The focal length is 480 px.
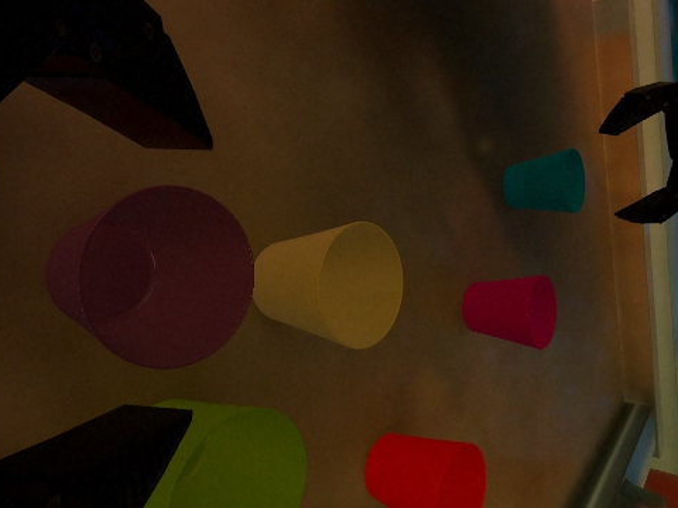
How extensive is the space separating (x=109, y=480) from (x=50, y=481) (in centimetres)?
2.0

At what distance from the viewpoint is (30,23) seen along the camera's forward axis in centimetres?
10.3

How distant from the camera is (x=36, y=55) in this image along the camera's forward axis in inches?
4.04

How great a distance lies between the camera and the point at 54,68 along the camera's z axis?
4.91 inches

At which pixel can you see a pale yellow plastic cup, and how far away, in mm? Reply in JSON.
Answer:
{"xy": [360, 285], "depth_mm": 351}

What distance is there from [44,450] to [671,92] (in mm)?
630

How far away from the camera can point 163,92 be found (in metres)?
0.15

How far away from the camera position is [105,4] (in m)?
0.12

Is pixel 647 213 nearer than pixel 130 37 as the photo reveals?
No

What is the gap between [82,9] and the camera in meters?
0.12

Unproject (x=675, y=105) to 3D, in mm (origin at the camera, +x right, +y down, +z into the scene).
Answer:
(378, -167, 518)

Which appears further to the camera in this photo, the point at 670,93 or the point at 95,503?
the point at 670,93

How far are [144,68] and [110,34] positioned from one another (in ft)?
0.06

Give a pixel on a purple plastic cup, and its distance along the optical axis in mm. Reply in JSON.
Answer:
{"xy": [160, 250], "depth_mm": 286}

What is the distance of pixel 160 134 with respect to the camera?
0.17 m

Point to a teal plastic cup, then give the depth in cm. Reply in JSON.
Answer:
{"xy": [541, 192], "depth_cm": 57.9}

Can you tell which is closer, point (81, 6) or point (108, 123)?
point (81, 6)

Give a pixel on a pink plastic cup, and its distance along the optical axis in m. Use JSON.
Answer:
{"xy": [533, 315], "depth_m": 0.549}

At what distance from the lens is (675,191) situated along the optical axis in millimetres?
567

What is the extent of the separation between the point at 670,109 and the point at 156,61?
1.944ft

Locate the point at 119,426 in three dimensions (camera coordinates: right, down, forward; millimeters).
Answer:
(-71, 56, 161)
